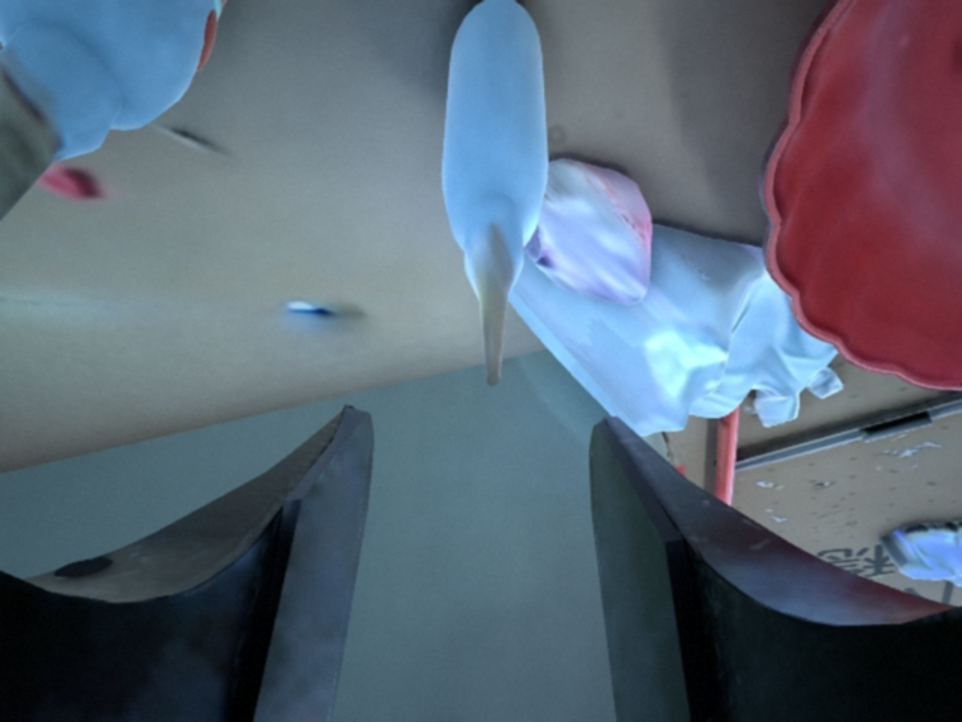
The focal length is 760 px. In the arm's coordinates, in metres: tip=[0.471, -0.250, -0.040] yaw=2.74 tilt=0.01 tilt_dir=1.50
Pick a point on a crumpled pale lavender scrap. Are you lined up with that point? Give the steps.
Crumpled pale lavender scrap: at (579, 232)
Spot straight below the gripper: (481, 303)
Error right in the image ≈ 0.031 m
Error up in the image ≈ -0.045 m (measured in the arm's xy plane; from this camera angle, the point appears above the landing spot)
Image right, in the arm's axes = (cos(yaw), sin(yaw)) = (cos(2.74), sin(2.74)) = (-0.920, 0.391)
Image up, in the arm's axes = (-sin(yaw), cos(yaw)) = (-0.391, -0.920)
Move = error right × image right + error up × image up = 0.031 × (-0.920, 0.391) + (-0.045) × (-0.391, -0.920) = (-0.011, 0.054) m
New position = tip + move = (0.471, -0.250) + (-0.011, 0.054) = (0.460, -0.196) m
Length of the move = √((-0.011)² + 0.054²) = 0.055 m
Lined up (within 0.02 m)? 0.055 ≥ 0.02, so no
